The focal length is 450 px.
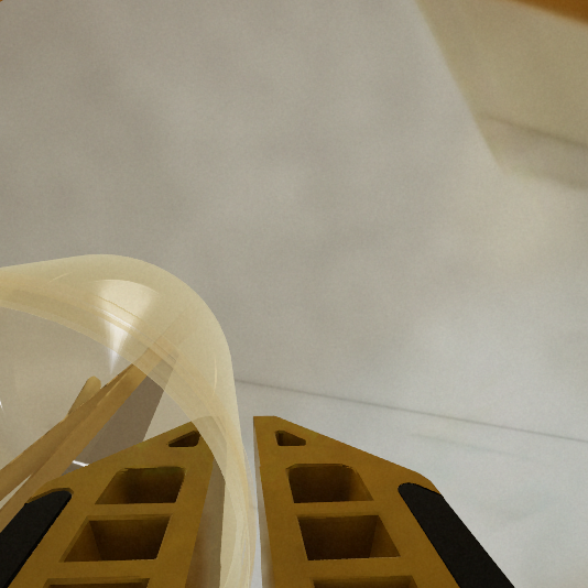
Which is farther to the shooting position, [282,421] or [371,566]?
[282,421]

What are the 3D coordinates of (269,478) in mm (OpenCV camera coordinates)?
(-4, 29, 68)

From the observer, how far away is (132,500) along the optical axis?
7.3 cm

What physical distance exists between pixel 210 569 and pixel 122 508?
2.0 centimetres

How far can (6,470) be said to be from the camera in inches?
4.00

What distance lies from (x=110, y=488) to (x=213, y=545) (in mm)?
20

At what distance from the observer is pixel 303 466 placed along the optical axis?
7.2 cm

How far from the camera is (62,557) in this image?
0.05 m

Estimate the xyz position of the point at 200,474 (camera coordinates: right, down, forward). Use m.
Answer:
(-0.015, 0.029, 0.068)

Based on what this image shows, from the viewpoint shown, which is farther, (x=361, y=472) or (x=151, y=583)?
(x=361, y=472)

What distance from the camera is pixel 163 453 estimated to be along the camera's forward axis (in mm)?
74

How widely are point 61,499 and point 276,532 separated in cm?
3.1

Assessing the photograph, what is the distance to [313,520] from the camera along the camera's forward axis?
6.0cm

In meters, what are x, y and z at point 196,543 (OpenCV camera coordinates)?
(-0.012, 0.031, 0.055)

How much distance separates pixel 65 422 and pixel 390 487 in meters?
0.09

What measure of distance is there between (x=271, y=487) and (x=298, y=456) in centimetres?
1.0

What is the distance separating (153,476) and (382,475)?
0.04 metres

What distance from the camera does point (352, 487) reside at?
72mm

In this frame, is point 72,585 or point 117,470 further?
point 117,470

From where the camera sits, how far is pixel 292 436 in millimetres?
82

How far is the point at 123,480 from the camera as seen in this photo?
70 millimetres
